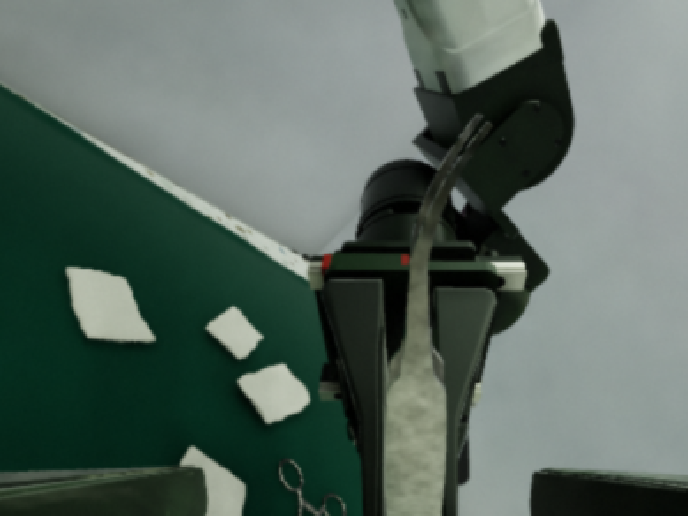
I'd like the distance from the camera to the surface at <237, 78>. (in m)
0.600m
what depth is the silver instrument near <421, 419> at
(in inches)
2.4in
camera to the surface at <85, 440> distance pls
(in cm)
24.7cm
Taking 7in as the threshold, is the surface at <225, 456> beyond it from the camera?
yes
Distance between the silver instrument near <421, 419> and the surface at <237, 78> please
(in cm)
62.3cm
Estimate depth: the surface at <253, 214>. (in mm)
743mm
